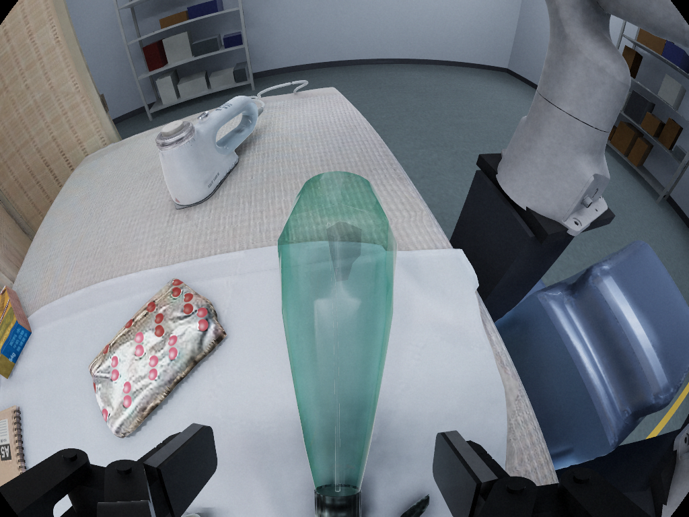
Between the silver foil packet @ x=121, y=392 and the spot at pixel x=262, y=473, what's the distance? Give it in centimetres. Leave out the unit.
14.2

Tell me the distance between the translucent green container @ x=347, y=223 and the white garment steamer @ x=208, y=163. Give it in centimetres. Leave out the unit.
26.0

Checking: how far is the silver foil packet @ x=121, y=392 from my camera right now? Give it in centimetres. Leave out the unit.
17.9

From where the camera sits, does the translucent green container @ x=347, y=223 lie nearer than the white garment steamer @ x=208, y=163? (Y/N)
Y.

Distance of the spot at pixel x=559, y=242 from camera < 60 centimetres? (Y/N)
Y.

